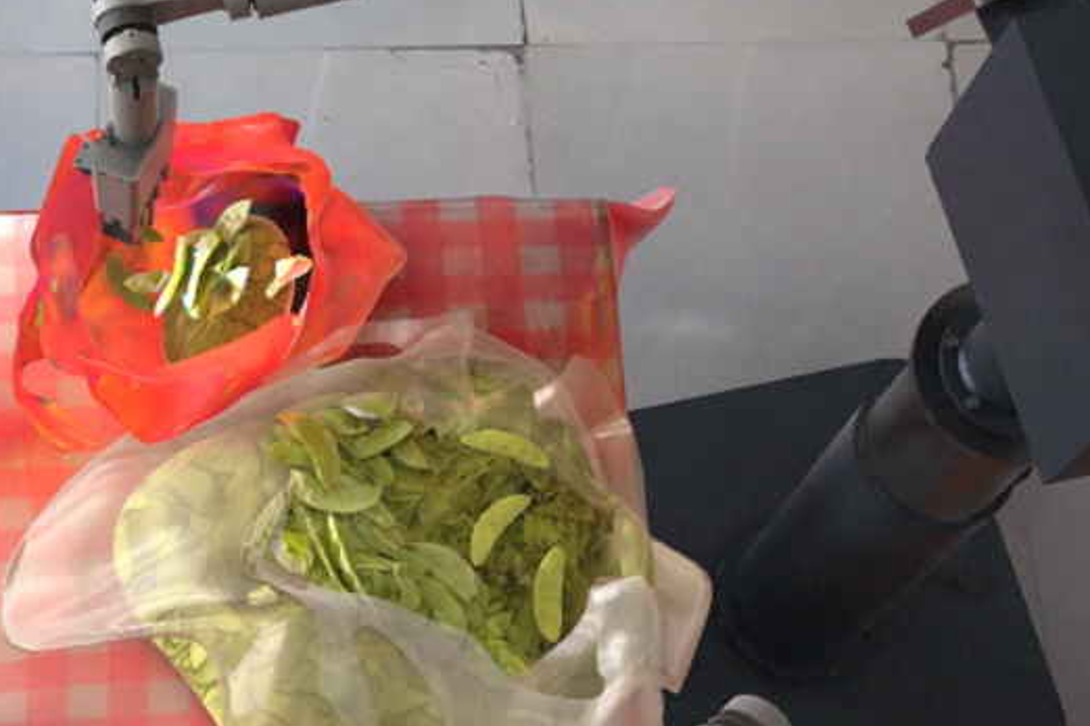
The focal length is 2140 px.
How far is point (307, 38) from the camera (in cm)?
301.5
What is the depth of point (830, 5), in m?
3.083
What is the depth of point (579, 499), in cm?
195.3
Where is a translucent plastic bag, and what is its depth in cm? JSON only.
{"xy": [280, 603], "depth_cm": 177.2}
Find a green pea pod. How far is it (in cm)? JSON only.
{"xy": [485, 524], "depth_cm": 191.4}
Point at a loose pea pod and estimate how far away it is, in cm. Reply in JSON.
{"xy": [345, 505], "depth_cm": 186.2}
